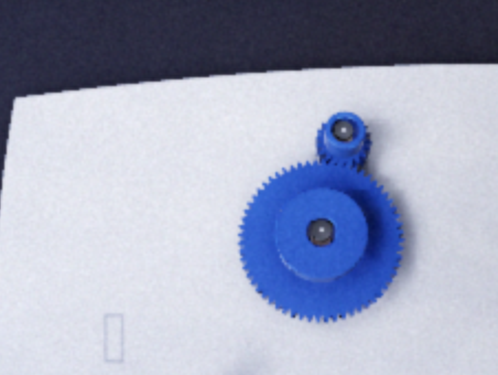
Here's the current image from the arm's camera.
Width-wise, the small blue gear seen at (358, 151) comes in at 0.9 inches.
